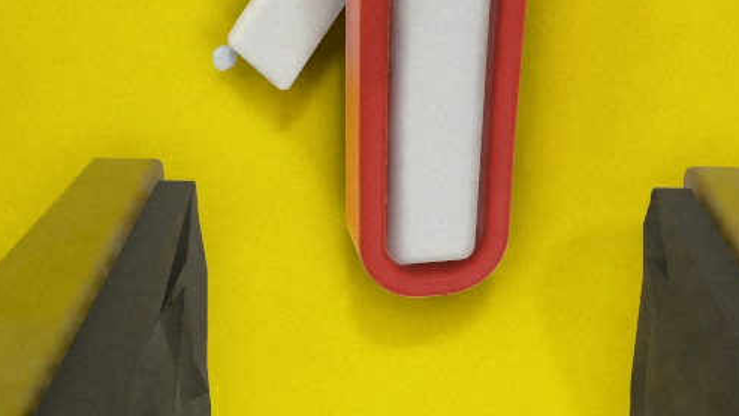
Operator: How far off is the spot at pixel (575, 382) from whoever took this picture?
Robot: 0.118 m
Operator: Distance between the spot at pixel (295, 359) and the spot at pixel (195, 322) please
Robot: 0.045 m
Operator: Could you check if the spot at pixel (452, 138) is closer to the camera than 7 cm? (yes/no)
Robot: no
